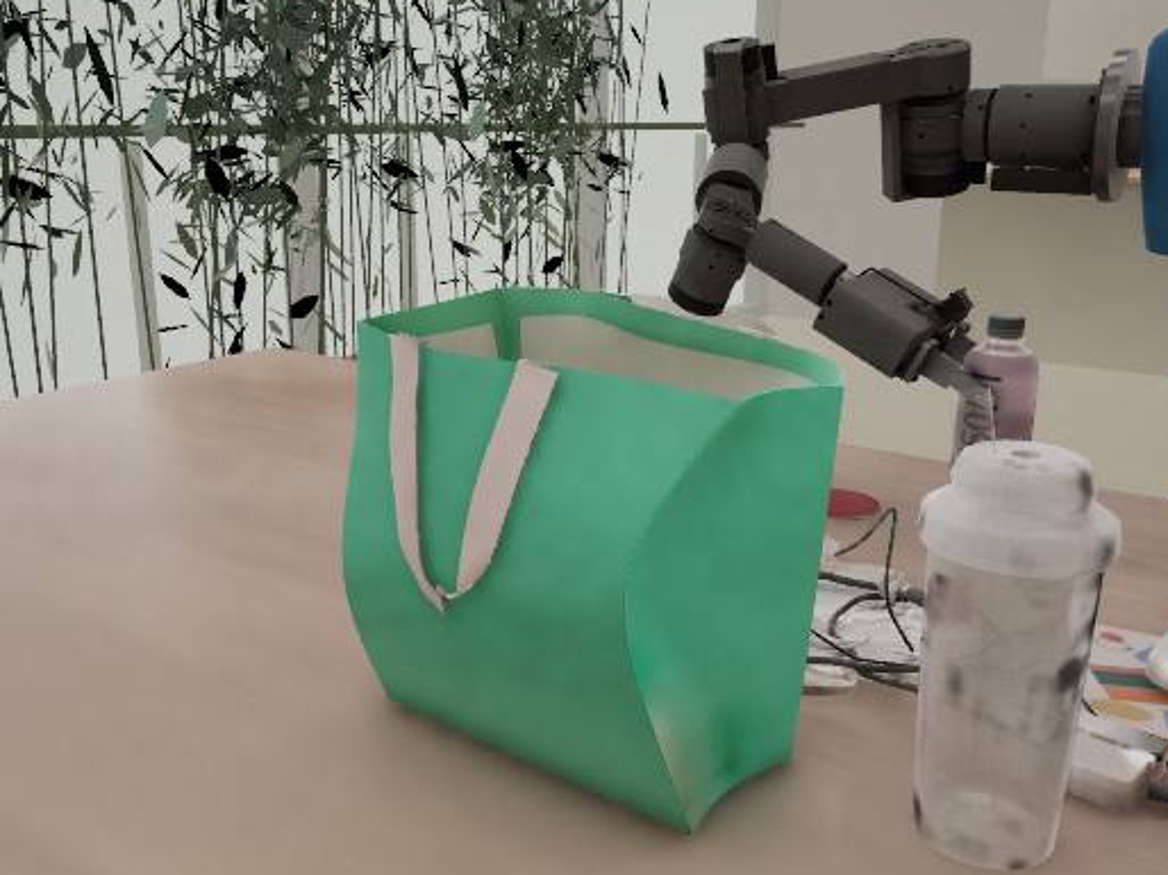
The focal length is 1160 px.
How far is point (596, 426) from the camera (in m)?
0.554
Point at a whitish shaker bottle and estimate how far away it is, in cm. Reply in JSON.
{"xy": [985, 789], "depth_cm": 56.9}
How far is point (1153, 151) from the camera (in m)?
1.227
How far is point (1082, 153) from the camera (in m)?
1.289
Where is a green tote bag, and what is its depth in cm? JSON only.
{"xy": [526, 610], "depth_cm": 57.7}
